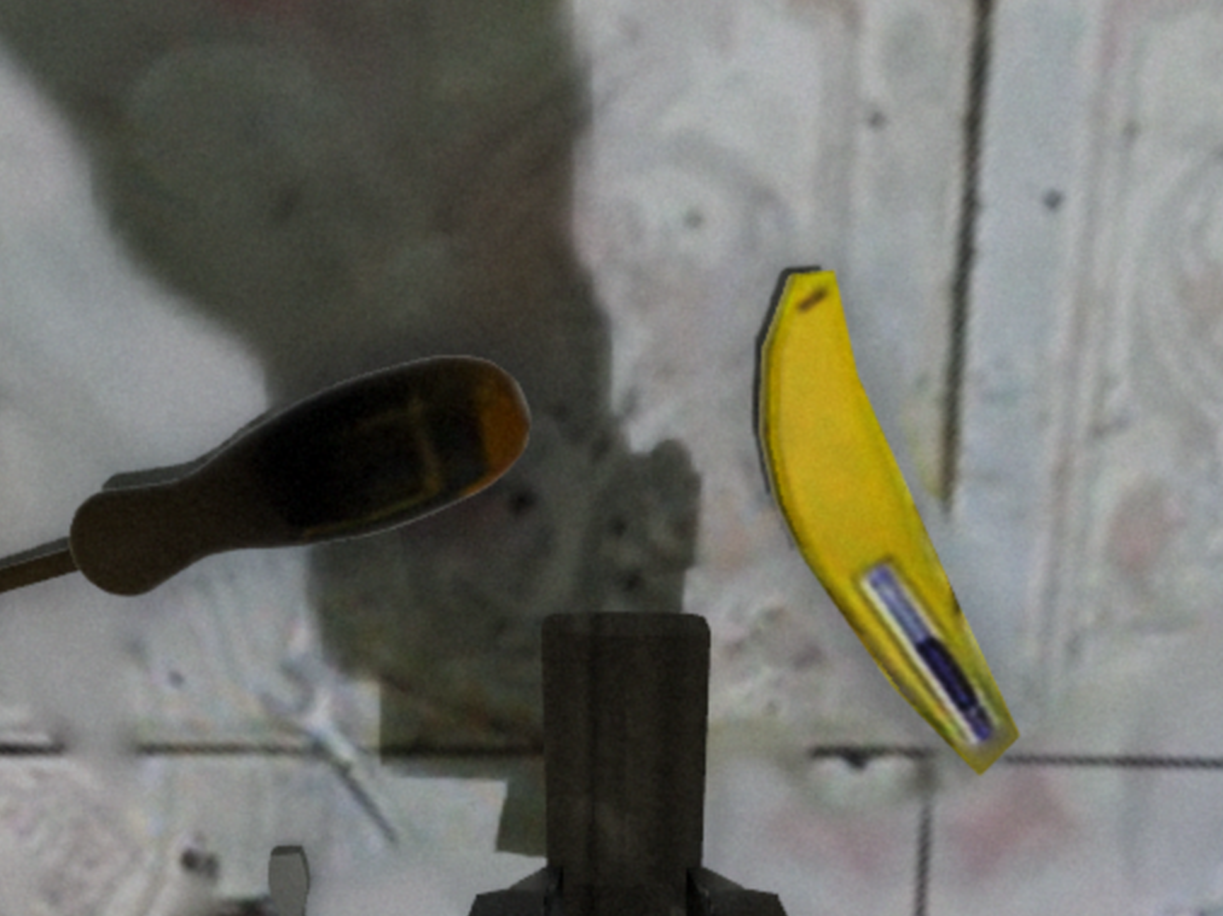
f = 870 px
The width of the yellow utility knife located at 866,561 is 3.0 centimeters.
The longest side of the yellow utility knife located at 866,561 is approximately 11.8 centimeters.
